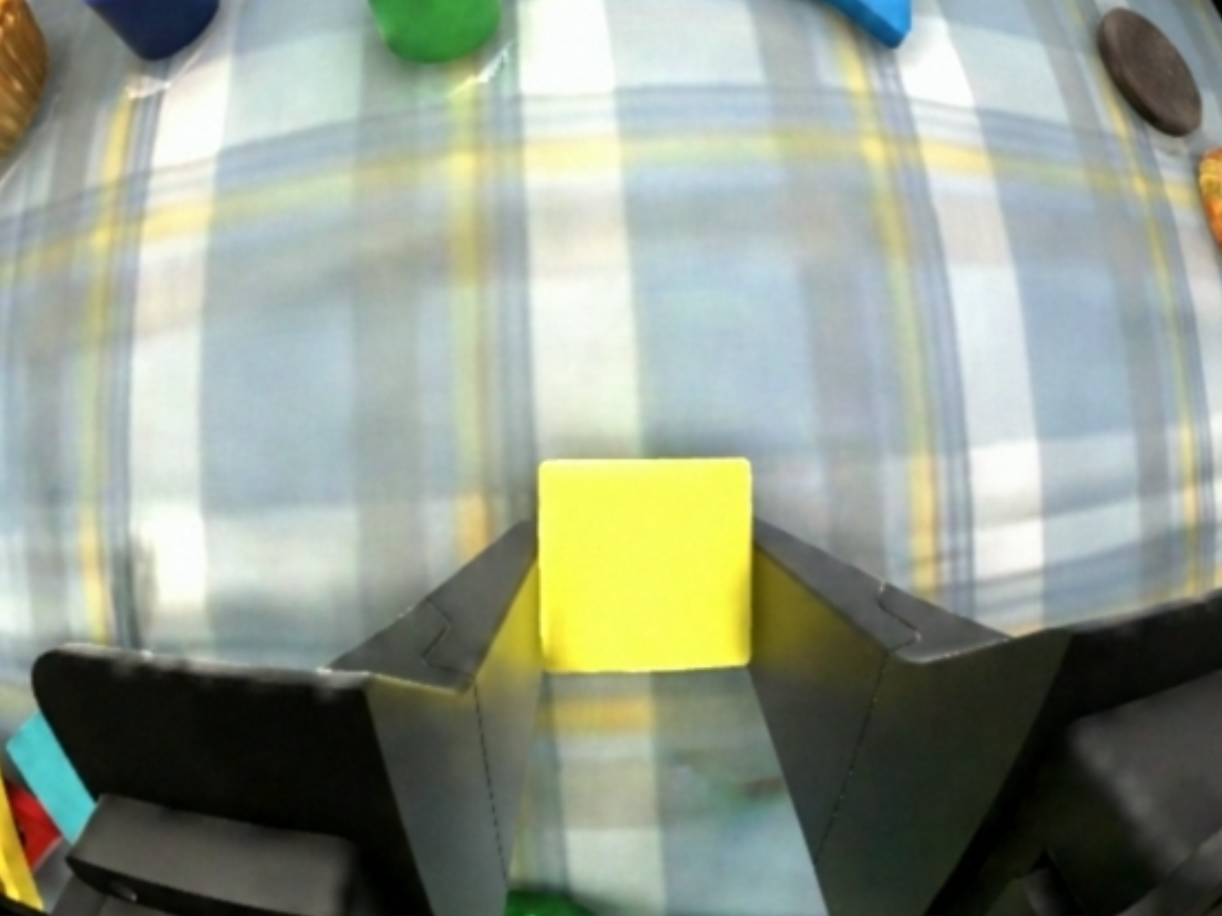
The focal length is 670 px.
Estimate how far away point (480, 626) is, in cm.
6.7
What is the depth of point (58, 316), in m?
0.123
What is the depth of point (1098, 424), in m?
0.126
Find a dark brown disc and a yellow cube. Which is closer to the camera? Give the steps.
Dark brown disc: at (1149, 60), depth ≈ 12.9 cm
Yellow cube: at (684, 560), depth ≈ 9.2 cm
Compare the depths: 9.2 < 12.9
Closer to the camera: yellow cube
